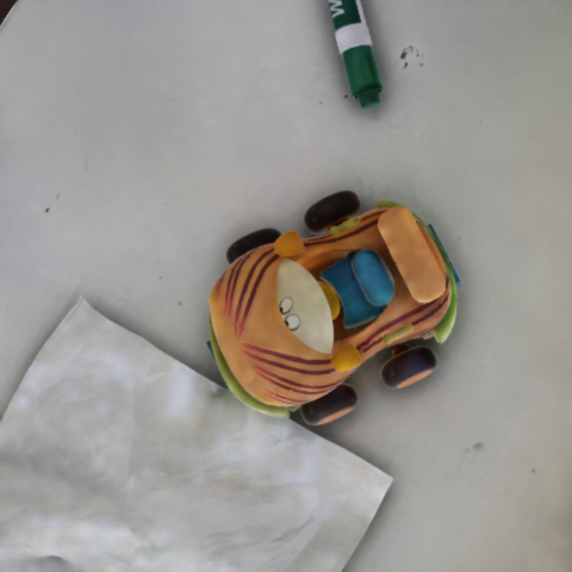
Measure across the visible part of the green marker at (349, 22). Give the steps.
Actual size ≈ 1.6 cm
Edge pixels: (333, 27), (364, 19)
Size in pixels = √((364 − 333)² + (27 − 19)²) = 32 px
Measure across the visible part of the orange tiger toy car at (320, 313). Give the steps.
Actual size ≈ 12.3 cm
Edge pixels: (217, 363), (445, 253)
Size in pixels = √((445 − 217)² + (363 − 253)²) = 253 px
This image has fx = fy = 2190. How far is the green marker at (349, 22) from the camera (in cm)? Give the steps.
Distance from the camera = focal length × actual size / size in pixels = 2190 × 1.6 / 32 = 109.5 cm
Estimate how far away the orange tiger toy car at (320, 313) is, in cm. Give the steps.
Distance from the camera = focal length × actual size / size in pixels = 2190 × 12.3 / 253 = 106.5 cm
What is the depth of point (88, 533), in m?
1.05
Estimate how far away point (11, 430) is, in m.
1.07
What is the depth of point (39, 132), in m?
1.10
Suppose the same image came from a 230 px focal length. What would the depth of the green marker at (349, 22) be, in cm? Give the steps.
Distance from the camera = focal length × actual size / size in pixels = 230 × 1.6 / 32 = 11.5 cm
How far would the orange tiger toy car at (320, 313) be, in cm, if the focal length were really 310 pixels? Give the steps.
Distance from the camera = focal length × actual size / size in pixels = 310 × 12.3 / 253 = 15.1 cm
